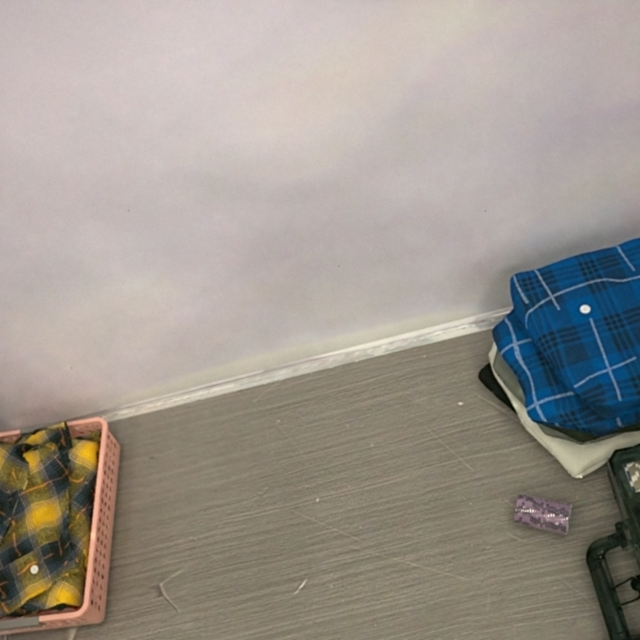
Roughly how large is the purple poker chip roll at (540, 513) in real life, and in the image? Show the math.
True span ≈ 6.7 cm
Edges: (515, 508), (569, 519)
Span in pixels = √((569 − 515)² + (519 − 508)²) = 55 px
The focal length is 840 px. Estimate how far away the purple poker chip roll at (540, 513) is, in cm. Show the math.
Distance = focal length × true span / span in pixels = 840 × 6.7 / 55 = 102.3 cm
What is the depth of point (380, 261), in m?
1.181
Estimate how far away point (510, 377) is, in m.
1.173
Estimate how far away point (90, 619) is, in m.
1.146
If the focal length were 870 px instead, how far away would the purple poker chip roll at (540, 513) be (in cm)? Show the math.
Distance = focal length × true span / span in pixels = 870 × 6.7 / 55 = 106.0 cm
